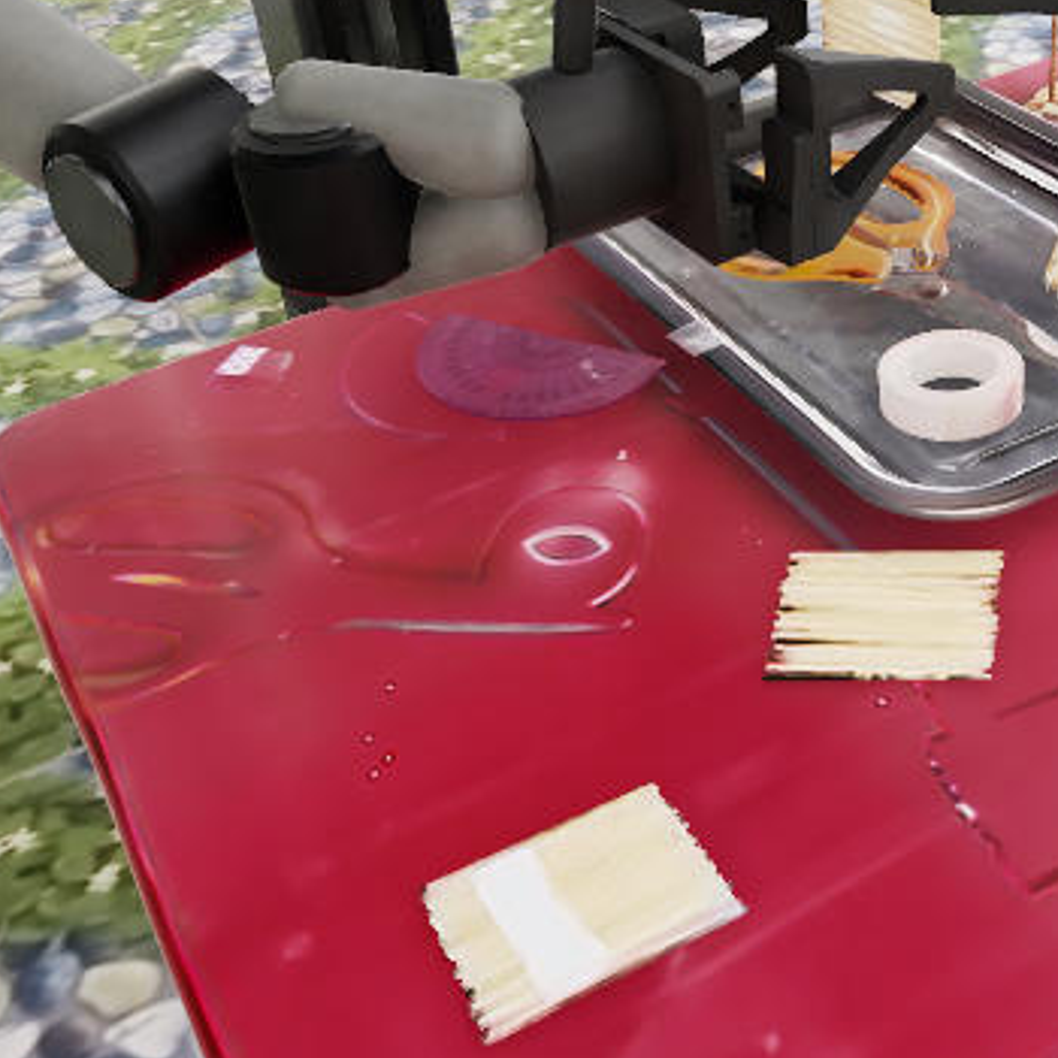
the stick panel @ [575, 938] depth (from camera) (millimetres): 411
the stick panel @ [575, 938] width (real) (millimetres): 67
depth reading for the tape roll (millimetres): 566
